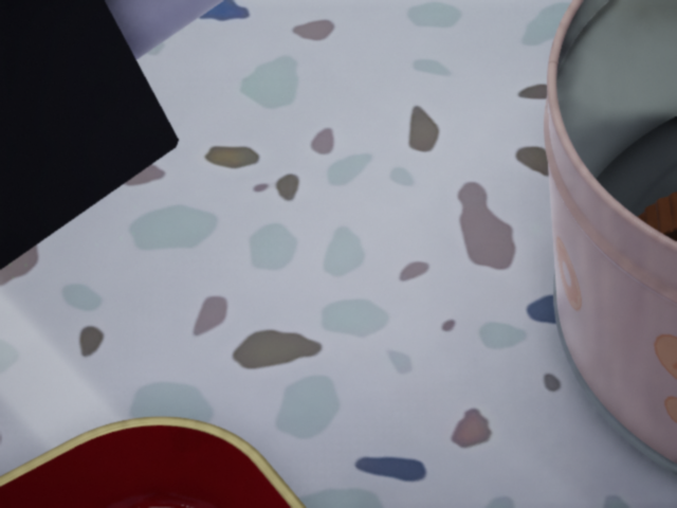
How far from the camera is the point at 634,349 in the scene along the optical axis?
48.6 cm

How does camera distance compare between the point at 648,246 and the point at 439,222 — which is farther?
the point at 439,222

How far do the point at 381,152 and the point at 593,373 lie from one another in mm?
99

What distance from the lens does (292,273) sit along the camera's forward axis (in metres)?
0.556

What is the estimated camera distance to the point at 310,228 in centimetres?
56.7

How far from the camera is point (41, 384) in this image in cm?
53.9

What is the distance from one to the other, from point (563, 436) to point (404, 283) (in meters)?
0.060

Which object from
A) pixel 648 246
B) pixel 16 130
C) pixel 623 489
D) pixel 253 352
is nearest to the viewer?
pixel 16 130

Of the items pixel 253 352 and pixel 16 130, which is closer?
pixel 16 130

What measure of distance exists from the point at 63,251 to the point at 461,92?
0.108 metres

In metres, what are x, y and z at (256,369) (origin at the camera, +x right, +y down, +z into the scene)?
(-0.019, 0.026, 0.535)

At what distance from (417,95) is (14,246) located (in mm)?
411

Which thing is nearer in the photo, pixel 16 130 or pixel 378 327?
pixel 16 130

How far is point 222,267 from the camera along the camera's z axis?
0.560 m

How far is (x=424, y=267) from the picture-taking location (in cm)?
55.3

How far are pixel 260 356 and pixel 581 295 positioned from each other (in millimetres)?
81

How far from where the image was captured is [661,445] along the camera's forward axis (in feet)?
1.635

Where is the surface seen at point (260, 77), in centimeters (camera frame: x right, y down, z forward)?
(-2.0, -4.5, 60.9)

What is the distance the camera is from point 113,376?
0.539 metres

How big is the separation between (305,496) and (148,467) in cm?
3.4

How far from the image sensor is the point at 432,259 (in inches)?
21.83

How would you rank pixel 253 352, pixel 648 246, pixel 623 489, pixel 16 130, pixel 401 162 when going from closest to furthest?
pixel 16 130 < pixel 648 246 < pixel 623 489 < pixel 253 352 < pixel 401 162

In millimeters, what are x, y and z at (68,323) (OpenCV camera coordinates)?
(-63, 16, 553)
